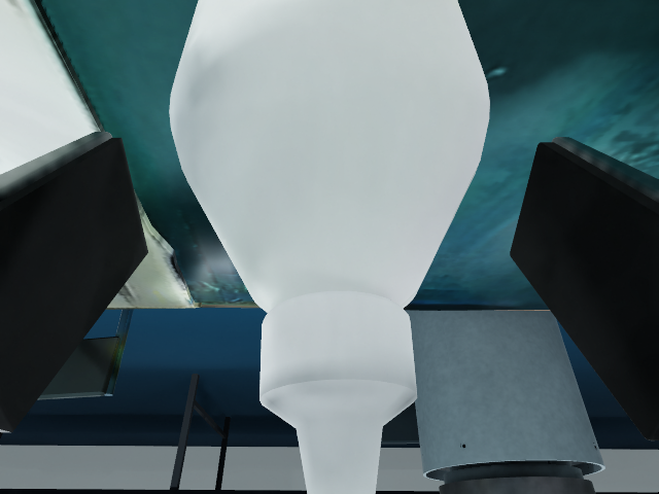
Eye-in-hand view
So how far is pixel (x=325, y=141) from pixel (x=434, y=266)? In cm, please. Answer in a sentence.
Pixel (x=325, y=141) and pixel (x=434, y=266) sit about 23.3 centimetres from each other.
Which of pixel (x=608, y=285) and pixel (x=509, y=30) is the camera farther from? Answer in a sentence.
For pixel (x=608, y=285) versus pixel (x=509, y=30), the deeper object is pixel (x=509, y=30).
which one is more distant pixel (x=129, y=311) or pixel (x=325, y=141)
Answer in a sentence.
Measured from the camera, the farther of pixel (x=129, y=311) and pixel (x=325, y=141) is pixel (x=129, y=311).
Give the depth of pixel (x=617, y=352) relative to the camera. In cm, please. Answer in a sentence.
The image puts pixel (x=617, y=352) at a depth of 6.4 centimetres.
For pixel (x=434, y=266) and pixel (x=465, y=218), how much farther from the camera is the first? In cm, please. Answer in a sentence.
The difference in camera distance, pixel (x=434, y=266) minus pixel (x=465, y=218), is 4.2 centimetres.
